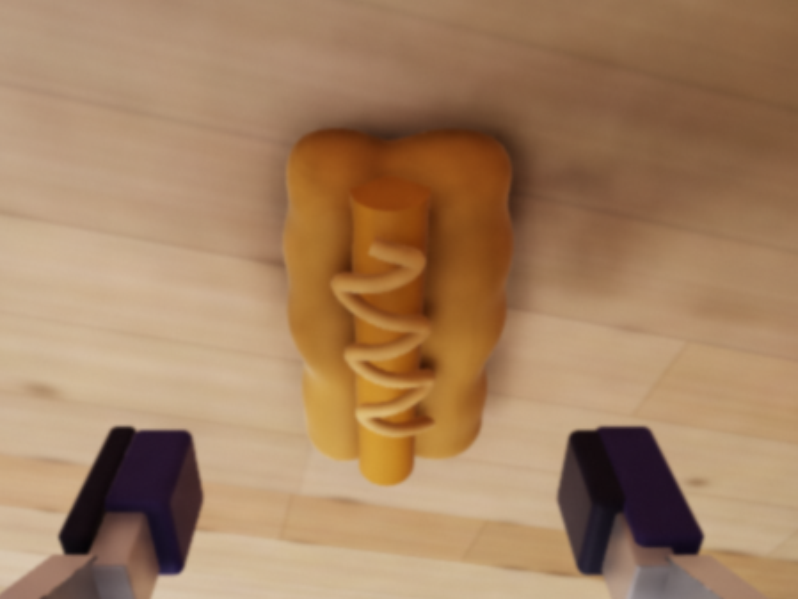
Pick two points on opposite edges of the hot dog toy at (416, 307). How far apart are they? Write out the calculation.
Real span ≈ 5.3 cm
Opposite edges: (286, 307), (506, 307)
Apparent span = 506 - 286 = 220 px
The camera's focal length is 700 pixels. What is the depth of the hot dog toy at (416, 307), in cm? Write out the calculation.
Distance = focal length · real span / apparent span = 700 · 5.3 / 220 = 16.9 cm
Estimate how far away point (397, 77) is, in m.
0.141
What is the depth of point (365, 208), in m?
0.134
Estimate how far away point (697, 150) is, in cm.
15.1
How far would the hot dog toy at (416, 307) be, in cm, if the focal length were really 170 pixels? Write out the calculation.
Distance = focal length · real span / apparent span = 170 · 5.3 / 220 = 4.1 cm
